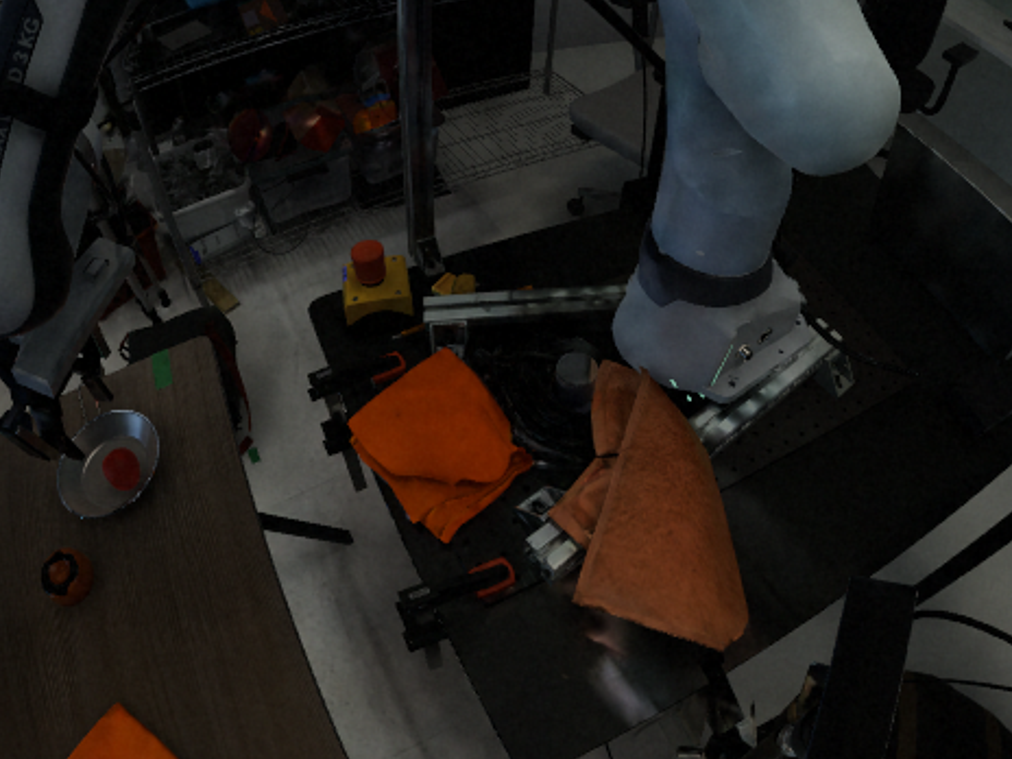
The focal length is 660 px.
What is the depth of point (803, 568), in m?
0.624
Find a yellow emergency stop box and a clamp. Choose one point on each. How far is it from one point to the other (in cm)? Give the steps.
Yellow emergency stop box: at (387, 284), depth ≈ 71.8 cm
Clamp: at (422, 598), depth ≈ 53.5 cm
Gap across the image ≈ 31.3 cm
Depth gap = 71.8 - 53.5 = 18.3 cm
Straight-line distance = √(gap across the image² + depth gap²) = √(31.3² + 18.3²) = 36.3 cm
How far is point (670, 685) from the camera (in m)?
0.552
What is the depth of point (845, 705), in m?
0.258
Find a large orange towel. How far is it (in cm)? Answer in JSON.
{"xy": [672, 565], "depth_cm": 53.9}
